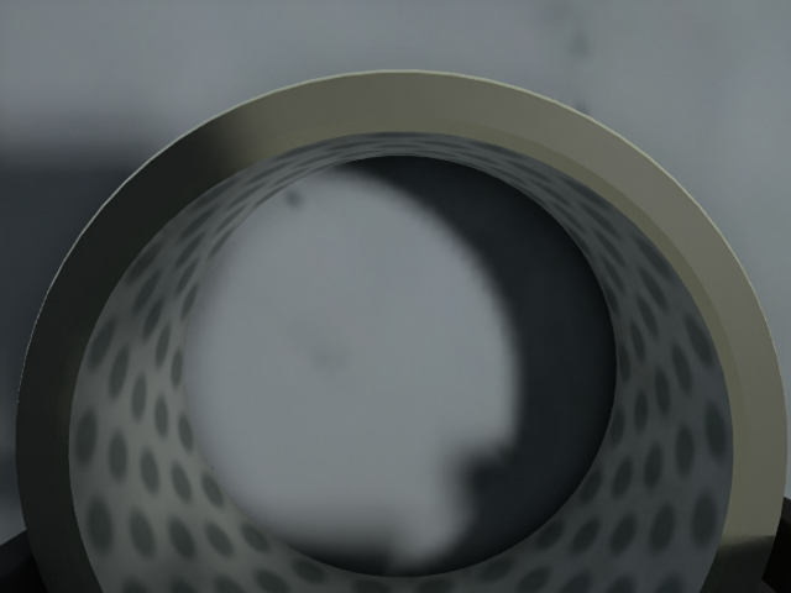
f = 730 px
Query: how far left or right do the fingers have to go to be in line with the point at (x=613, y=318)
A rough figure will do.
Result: Measured left/right from the fingertips, the point at (x=613, y=318) sits 0.03m to the right.
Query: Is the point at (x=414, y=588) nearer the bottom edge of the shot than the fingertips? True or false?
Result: True.
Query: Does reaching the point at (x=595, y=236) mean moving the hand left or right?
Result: To grasp the point at (x=595, y=236), the jaws have to slide right.
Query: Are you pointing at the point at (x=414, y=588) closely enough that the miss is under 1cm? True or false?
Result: false
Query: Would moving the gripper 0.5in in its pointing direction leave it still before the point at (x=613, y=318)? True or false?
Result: true
